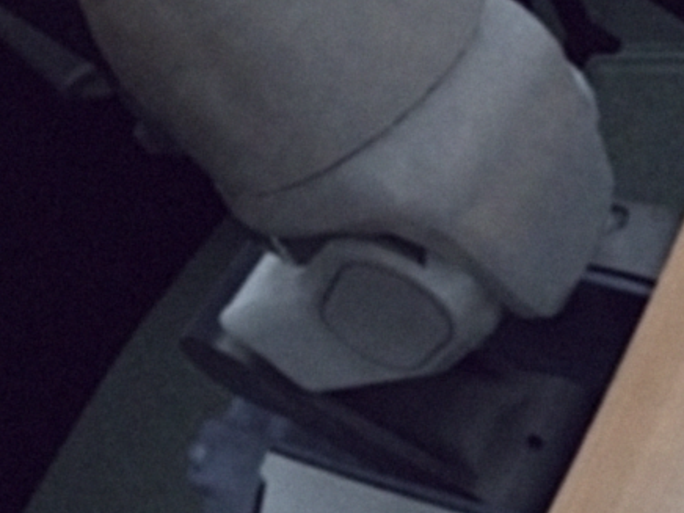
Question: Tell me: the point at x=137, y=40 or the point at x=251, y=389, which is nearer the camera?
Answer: the point at x=137, y=40

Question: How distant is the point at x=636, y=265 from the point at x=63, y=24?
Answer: 0.617 m

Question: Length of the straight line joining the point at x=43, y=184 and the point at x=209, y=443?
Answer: 1.231 m

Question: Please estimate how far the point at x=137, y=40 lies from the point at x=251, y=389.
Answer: 0.550 m

